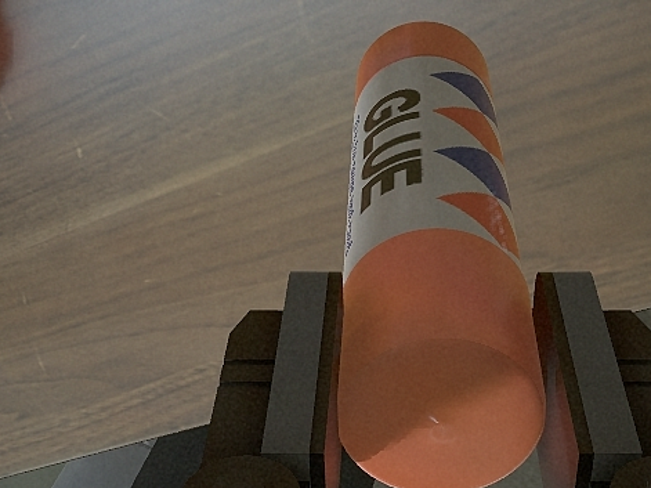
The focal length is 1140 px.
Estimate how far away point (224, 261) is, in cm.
43.9
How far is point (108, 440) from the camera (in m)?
0.526
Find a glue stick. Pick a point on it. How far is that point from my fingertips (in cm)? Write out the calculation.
Where the fingertips would meet: at (439, 357), depth ~ 15.0 cm
Glue stick: at (425, 67), depth ~ 20.1 cm
Forward = object depth - fingertip depth = 20.1 - 15.0 = 5.1 cm
Right of the fingertips ~ -0.1 cm
Down from the fingertips ~ -4.9 cm
Straight-line distance = sqrt(forward**2 + right**2 + down**2) = sqrt(5.1**2 + (-0.1)**2 + (-4.9)**2) = 7.1 cm
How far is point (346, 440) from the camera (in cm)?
14.4
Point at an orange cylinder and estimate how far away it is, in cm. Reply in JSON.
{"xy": [455, 389], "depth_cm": 13.9}
